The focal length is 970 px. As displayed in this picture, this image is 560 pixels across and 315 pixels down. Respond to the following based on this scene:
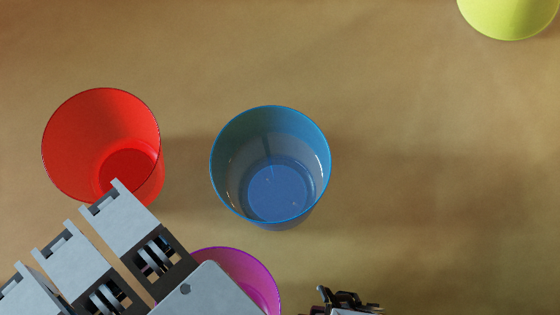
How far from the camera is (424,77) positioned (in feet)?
2.330

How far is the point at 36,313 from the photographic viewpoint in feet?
1.533

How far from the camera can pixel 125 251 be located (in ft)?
1.532

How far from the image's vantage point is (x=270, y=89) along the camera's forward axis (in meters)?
0.714

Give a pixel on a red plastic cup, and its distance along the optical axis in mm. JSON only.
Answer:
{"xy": [90, 119], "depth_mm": 665}

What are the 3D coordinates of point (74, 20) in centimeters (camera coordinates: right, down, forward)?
(-15.7, -10.5, 73.7)

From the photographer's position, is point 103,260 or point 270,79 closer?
point 103,260

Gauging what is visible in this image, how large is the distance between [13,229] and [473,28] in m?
0.368

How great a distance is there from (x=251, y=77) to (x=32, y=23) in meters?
0.175

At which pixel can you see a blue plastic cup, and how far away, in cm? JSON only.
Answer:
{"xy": [280, 152], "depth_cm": 65.6}

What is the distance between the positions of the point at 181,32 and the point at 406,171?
199mm

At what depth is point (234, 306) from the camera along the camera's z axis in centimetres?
44.6

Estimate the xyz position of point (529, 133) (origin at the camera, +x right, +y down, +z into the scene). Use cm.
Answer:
(18.0, -1.8, 69.5)

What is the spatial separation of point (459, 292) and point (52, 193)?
0.299m

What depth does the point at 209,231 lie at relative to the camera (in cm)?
68.8

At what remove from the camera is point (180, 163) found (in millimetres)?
702

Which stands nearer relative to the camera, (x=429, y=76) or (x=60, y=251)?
(x=60, y=251)

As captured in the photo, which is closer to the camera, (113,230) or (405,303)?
(113,230)

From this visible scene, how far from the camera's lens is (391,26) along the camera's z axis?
72.2 cm
